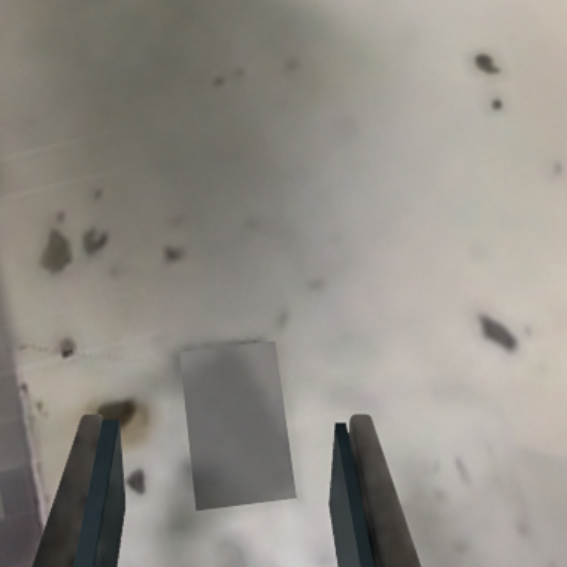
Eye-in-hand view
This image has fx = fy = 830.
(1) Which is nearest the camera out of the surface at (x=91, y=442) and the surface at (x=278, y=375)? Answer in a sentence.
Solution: In the depth comparison of the surface at (x=91, y=442) and the surface at (x=278, y=375), the closer one is the surface at (x=91, y=442).
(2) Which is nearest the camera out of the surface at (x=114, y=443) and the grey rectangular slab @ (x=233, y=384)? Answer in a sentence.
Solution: In the depth comparison of the surface at (x=114, y=443) and the grey rectangular slab @ (x=233, y=384), the closer one is the surface at (x=114, y=443).
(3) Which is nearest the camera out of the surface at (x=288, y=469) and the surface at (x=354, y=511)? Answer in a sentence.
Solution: In the depth comparison of the surface at (x=288, y=469) and the surface at (x=354, y=511), the closer one is the surface at (x=354, y=511).
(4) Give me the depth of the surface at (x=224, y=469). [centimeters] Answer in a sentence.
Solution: The estimated depth of the surface at (x=224, y=469) from the camera is 17.5cm.
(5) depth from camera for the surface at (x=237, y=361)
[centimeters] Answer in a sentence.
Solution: The range from the camera to the surface at (x=237, y=361) is 18.1cm.
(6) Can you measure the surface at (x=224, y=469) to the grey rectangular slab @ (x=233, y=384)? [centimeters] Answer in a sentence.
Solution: The vector from the surface at (x=224, y=469) to the grey rectangular slab @ (x=233, y=384) has a length of 1.8cm.
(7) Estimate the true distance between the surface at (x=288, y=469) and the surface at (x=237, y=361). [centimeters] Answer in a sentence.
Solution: The distance separating the surface at (x=288, y=469) and the surface at (x=237, y=361) is roughly 2.5cm.
